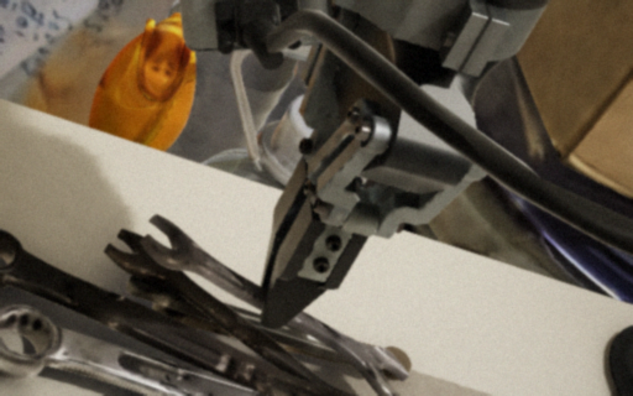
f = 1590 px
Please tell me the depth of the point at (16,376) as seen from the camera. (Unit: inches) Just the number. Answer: 20.0
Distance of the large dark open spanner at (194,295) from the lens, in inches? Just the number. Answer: 22.0
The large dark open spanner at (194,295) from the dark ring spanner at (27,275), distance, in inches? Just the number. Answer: 2.4
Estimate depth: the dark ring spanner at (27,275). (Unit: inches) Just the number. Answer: 20.9
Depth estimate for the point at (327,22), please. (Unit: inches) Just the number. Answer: 13.5
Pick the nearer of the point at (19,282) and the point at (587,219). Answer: point at (587,219)
